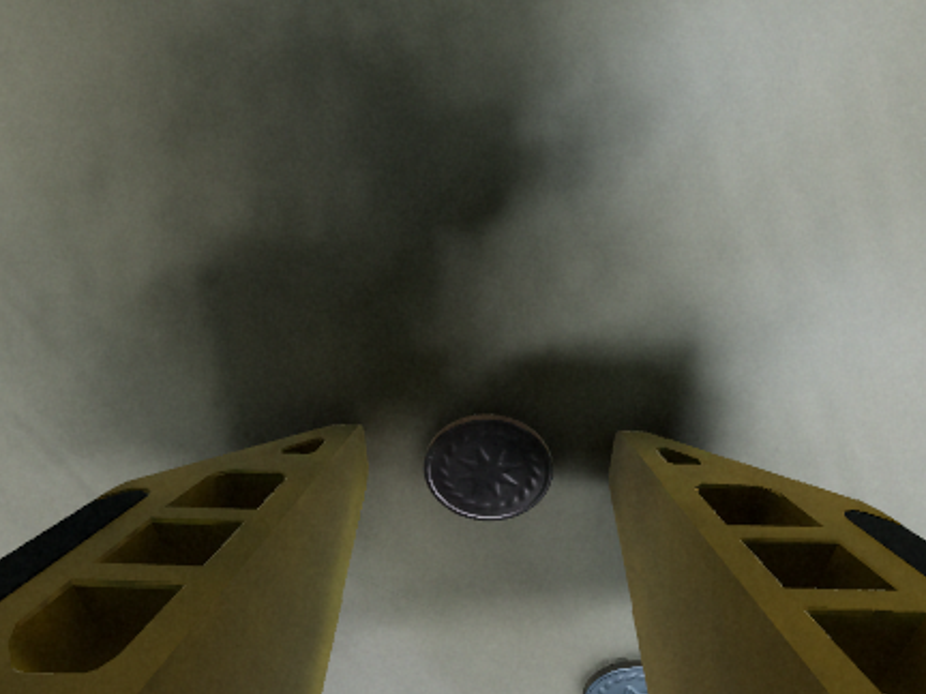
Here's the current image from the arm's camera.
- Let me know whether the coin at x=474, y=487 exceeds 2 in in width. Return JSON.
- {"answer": false}
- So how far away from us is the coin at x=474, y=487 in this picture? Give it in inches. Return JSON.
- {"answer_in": 3.8}
